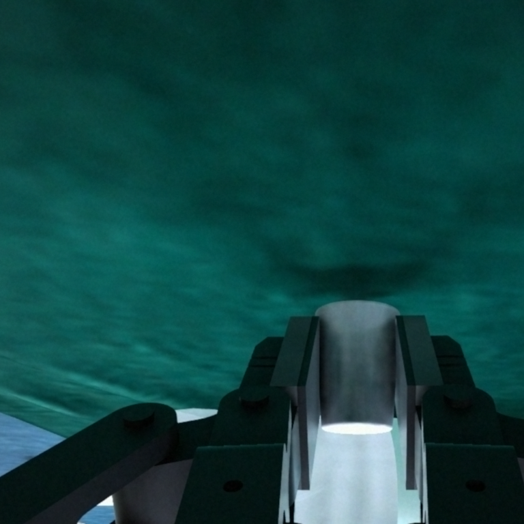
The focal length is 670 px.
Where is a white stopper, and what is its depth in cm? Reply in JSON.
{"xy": [353, 367], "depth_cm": 14.5}
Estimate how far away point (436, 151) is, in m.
0.113
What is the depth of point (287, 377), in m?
0.124
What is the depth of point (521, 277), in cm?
15.7
